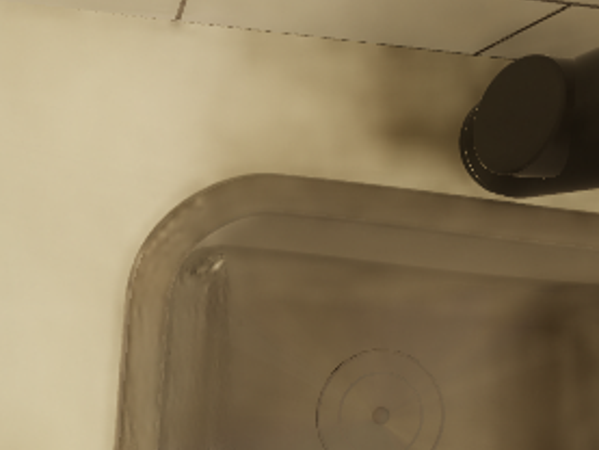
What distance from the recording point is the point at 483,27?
0.184 m

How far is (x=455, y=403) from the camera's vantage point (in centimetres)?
27.5

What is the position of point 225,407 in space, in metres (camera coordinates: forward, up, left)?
(0.234, -0.081, 0.036)

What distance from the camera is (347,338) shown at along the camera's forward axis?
0.257 meters

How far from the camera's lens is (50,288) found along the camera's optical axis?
0.486ft

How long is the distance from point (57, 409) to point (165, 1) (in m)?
0.126

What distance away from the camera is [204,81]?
0.170m

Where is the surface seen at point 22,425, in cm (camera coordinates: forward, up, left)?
(14.2, -6.1, 8.4)

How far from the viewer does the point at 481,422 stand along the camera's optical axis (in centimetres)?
28.0

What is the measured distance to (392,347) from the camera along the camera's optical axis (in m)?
0.265

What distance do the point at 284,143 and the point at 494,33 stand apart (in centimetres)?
6.8

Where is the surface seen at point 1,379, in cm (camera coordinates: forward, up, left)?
(14.1, -4.7, 9.0)

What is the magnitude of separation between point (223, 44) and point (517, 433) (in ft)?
0.735

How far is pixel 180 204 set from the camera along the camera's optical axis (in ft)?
0.533

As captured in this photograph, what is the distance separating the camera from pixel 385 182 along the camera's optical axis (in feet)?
0.628
